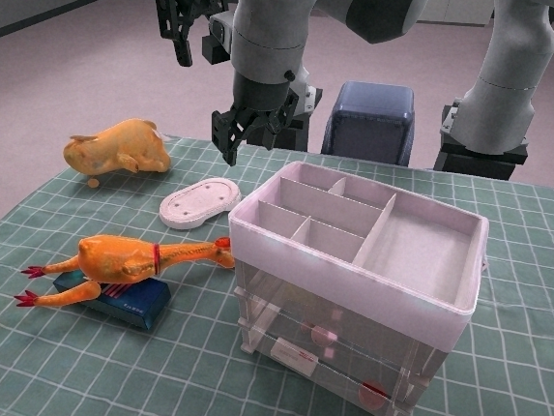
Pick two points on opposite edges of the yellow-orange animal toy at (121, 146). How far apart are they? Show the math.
True span ≈ 9.5 cm
Endpoints: (120, 123), (122, 168)
Span in the image = √((122 − 120)² + (168 − 123)²) = 45 px
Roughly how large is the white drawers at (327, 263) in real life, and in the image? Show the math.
True span ≈ 21.5 cm
Endpoints: (232, 209), (459, 337)
Span in the image = √((459 − 232)² + (337 − 209)²) = 261 px
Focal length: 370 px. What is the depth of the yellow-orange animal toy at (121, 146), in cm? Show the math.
Depth = focal length × true span / span in the image = 370 × 9.5 / 45 = 78.1 cm
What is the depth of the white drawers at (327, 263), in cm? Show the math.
Depth = focal length × true span / span in the image = 370 × 21.5 / 261 = 30.5 cm
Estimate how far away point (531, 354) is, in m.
0.489
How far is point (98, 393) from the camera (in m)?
0.463
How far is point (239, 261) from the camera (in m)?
0.387
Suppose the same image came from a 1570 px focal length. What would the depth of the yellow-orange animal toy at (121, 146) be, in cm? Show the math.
Depth = focal length × true span / span in the image = 1570 × 9.5 / 45 = 331.4 cm
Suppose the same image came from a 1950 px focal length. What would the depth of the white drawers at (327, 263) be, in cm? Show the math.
Depth = focal length × true span / span in the image = 1950 × 21.5 / 261 = 160.6 cm
